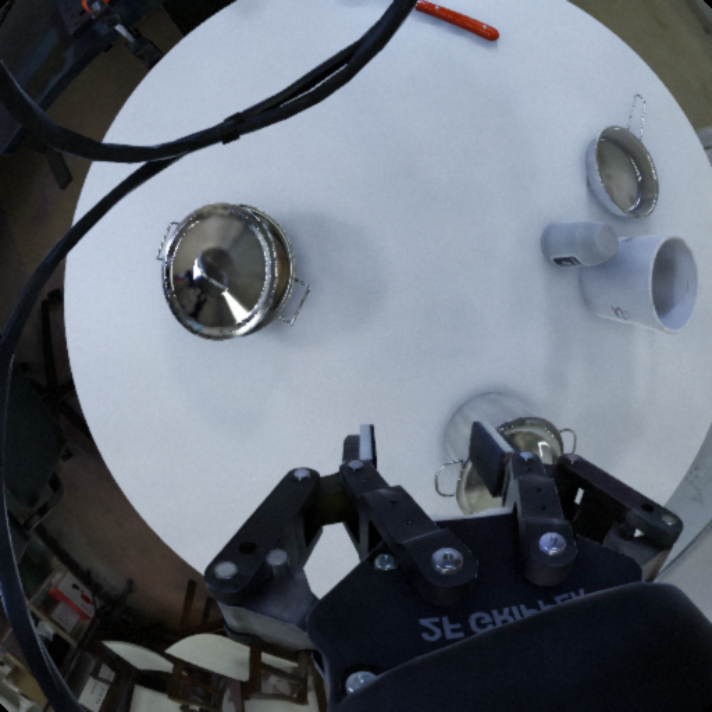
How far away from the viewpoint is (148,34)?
72.7 cm

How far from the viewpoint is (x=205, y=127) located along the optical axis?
23.8 centimetres

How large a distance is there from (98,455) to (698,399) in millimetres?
1806

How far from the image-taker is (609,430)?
32.0 centimetres

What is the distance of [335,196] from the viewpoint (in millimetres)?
260

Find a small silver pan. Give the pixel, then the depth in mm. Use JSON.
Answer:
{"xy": [630, 187], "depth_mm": 255}

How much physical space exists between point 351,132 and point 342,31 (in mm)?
120

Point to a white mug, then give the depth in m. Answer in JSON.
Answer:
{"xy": [658, 282], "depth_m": 0.236}

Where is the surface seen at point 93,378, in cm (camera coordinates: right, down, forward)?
(-27.8, 2.4, 28.9)

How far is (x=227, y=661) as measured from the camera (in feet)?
3.08

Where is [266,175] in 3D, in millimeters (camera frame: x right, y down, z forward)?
(-75, -151, 253)

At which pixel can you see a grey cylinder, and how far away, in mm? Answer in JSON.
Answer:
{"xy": [577, 235], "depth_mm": 219}

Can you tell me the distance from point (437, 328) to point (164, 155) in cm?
24.6

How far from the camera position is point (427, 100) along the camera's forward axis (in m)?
0.24

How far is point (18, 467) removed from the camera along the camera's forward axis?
22.39 inches

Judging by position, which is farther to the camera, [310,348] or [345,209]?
[310,348]

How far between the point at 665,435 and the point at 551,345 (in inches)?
10.74

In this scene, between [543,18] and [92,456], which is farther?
[92,456]

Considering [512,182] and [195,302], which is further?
[512,182]

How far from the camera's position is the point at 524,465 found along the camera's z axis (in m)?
0.11

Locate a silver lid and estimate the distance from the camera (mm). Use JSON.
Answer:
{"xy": [234, 249], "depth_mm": 219}
